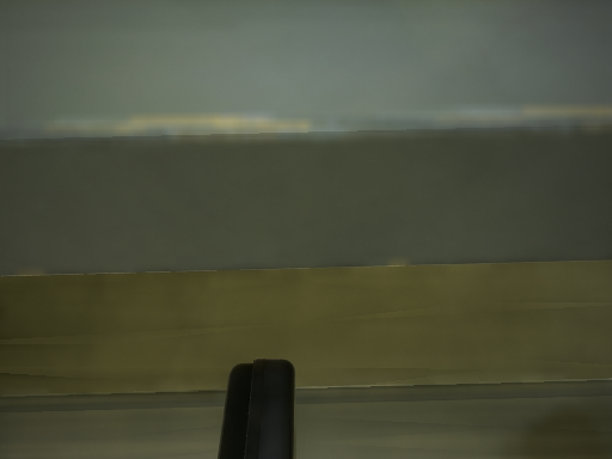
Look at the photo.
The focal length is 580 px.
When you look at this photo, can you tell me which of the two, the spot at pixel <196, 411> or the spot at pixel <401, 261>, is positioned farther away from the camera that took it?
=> The spot at pixel <196, 411>
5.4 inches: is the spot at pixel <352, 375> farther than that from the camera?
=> Yes
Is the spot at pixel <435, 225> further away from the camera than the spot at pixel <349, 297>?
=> No
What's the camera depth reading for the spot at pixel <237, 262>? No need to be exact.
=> ~3 inches
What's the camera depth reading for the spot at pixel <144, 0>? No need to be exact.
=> ~3 inches
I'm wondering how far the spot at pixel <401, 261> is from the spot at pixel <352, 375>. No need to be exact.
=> ~5 inches
